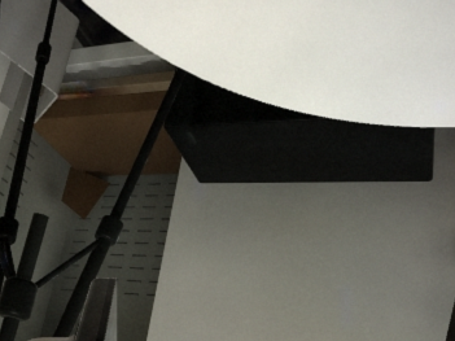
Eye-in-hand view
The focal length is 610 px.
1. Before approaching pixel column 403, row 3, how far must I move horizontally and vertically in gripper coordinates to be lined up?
13.0 centimetres right, 8.4 centimetres up
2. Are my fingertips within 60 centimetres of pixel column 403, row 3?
yep
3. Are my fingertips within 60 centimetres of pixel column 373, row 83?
yep
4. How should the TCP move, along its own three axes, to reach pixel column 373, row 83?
13.8 centimetres right, 2.4 centimetres up, 35.9 centimetres forward
